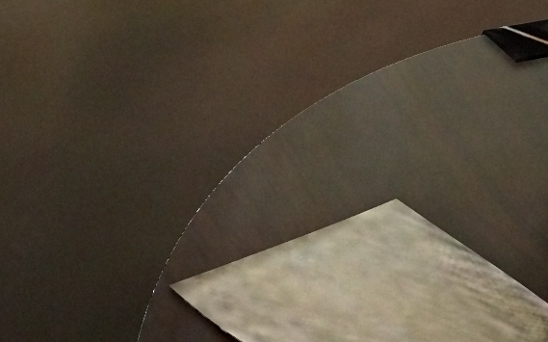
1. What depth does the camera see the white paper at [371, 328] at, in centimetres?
91.1 centimeters
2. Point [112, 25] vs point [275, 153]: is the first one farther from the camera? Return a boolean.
true
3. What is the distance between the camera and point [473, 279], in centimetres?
94.9 centimeters
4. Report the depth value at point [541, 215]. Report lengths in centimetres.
100.2 centimeters
